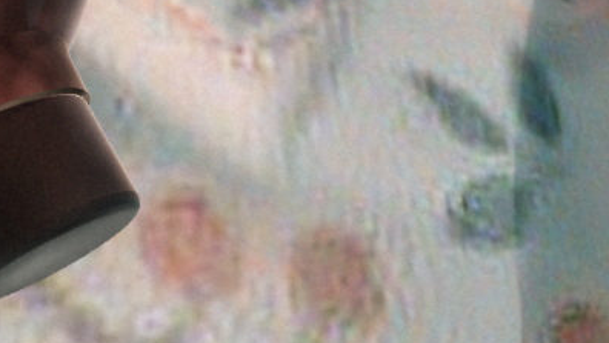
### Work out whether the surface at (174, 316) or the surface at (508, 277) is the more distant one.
The surface at (508, 277)

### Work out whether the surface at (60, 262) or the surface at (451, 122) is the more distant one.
The surface at (451, 122)

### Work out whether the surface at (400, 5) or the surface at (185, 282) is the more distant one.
The surface at (400, 5)

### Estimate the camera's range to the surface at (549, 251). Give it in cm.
About 23.8 cm

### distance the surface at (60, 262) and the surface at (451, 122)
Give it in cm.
About 11.4 cm

